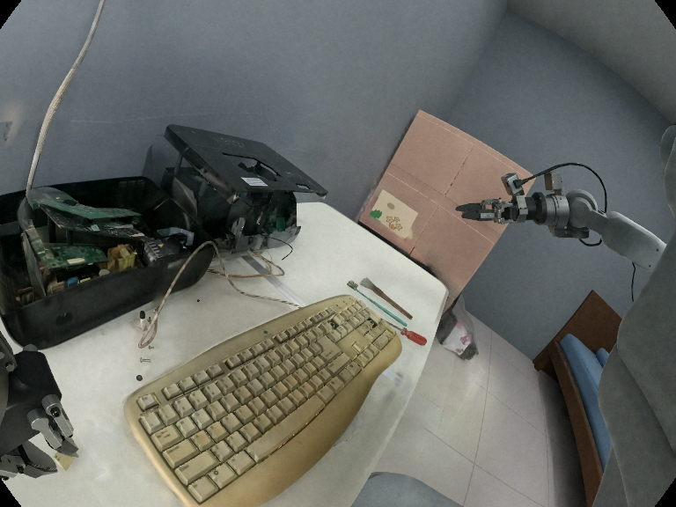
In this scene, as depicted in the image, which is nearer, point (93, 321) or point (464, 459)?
point (93, 321)

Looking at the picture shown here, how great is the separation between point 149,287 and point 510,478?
1552 mm

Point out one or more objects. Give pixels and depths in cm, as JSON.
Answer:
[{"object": "beige wall cable", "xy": [41, 141], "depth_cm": 17.7}, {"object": "brown handled brush", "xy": [368, 282], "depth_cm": 66.0}, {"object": "black plastic cover", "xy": [196, 145], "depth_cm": 38.8}, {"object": "cream keyboard", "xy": [295, 396], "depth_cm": 29.3}]

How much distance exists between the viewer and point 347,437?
0.295 metres

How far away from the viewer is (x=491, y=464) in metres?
0.886

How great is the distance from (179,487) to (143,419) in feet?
0.230

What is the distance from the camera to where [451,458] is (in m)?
0.871

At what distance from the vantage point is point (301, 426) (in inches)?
10.46

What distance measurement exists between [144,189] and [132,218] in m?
0.076

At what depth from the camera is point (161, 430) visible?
0.597 ft

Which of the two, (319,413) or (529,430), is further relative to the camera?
(529,430)

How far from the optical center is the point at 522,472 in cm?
87.2

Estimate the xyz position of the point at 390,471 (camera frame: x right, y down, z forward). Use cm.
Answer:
(18.0, 74.8, 74.4)

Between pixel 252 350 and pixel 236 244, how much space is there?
0.769 ft

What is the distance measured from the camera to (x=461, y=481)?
770 mm

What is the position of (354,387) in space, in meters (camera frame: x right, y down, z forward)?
(0.022, 0.183, 0.352)

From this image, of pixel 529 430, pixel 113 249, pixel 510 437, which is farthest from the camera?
pixel 529 430

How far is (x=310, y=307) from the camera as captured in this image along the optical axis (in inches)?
17.94
